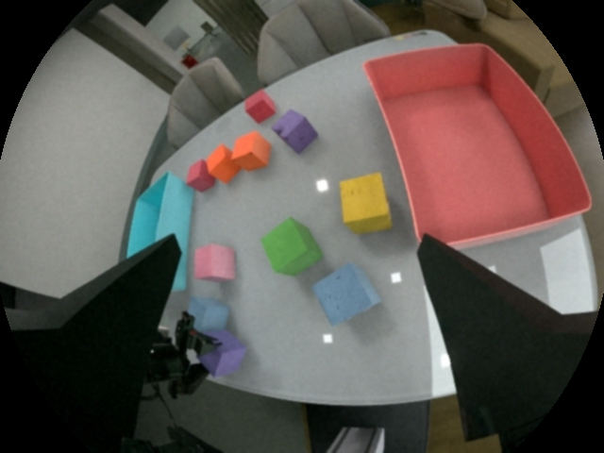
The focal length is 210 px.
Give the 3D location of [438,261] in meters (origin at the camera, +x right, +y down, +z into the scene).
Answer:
(0.047, 0.012, 0.063)

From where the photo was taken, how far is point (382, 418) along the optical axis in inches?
21.06

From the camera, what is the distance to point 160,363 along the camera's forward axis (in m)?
0.19

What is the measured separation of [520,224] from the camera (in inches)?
7.48

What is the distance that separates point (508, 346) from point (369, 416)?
90.5 cm

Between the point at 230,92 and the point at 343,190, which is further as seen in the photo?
the point at 230,92

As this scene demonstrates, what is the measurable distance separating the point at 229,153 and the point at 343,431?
1044 millimetres

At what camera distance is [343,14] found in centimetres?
47.3

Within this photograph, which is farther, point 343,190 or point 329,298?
point 343,190

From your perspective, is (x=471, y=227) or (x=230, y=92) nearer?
(x=471, y=227)

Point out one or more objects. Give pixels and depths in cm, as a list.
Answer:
- orange block (224, 171): 47.2 cm
- pink bin (454, 138): 27.0 cm
- blue block (351, 284): 24.1 cm
- pink block (209, 256): 36.9 cm
- red block (257, 105): 46.3 cm
- yellow block (372, 193): 25.9 cm

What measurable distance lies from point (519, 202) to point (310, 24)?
85.4cm

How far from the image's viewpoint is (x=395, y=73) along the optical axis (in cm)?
28.8

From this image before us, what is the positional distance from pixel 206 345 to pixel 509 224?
0.46 m

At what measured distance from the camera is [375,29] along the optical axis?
44.5 centimetres

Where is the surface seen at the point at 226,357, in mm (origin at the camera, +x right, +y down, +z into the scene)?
(-123, 212, 286)

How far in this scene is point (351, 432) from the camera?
20.93 inches

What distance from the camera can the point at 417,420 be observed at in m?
0.47
